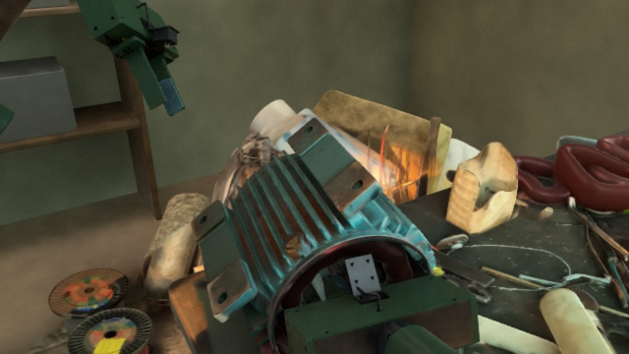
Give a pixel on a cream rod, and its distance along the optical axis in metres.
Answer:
(575,329), 0.553 metres

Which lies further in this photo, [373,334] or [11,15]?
[11,15]

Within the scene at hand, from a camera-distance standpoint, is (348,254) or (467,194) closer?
(348,254)

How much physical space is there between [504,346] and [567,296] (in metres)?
0.093

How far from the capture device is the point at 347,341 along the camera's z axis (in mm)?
411

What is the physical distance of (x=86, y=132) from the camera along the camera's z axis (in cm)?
218.4

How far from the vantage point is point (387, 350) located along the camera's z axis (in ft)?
1.295

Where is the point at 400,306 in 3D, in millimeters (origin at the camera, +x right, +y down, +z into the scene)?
(73, 110, 442)

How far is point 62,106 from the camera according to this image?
2133 millimetres

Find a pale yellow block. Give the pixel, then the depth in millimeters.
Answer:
[478,183], 798 millimeters

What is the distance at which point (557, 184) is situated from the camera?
0.923 meters

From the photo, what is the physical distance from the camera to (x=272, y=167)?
622 mm

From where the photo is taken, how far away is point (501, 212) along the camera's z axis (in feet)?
2.717

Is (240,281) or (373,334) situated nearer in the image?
(373,334)

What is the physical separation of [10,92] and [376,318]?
206.5 centimetres

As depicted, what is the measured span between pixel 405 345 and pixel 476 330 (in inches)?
3.93

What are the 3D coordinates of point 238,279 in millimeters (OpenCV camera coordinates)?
(-72, 98, 492)

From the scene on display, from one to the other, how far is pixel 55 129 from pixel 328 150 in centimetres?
194.1

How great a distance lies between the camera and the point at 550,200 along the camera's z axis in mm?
896

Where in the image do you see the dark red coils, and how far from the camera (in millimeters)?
(609, 198), 857 millimeters
